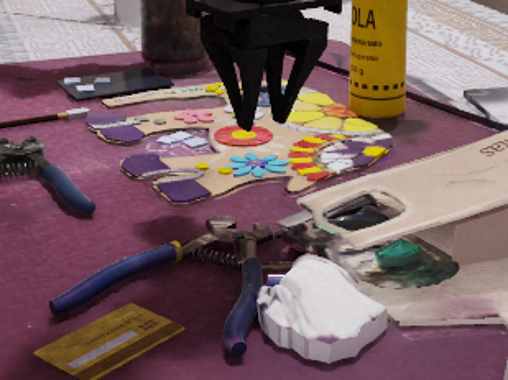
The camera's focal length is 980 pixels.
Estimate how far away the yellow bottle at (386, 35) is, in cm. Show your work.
Physical size ≈ 5.9 cm
Endpoints: (350, 35), (407, 36)
Size in pixels = √((407 - 350)² + (36 - 35)²) = 57 px
Depth = focal length × physical size / size in pixels = 980 × 5.9 / 57 = 101.4 cm
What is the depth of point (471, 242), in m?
0.720
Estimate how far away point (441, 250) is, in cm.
73.8
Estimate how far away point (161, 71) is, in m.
1.215
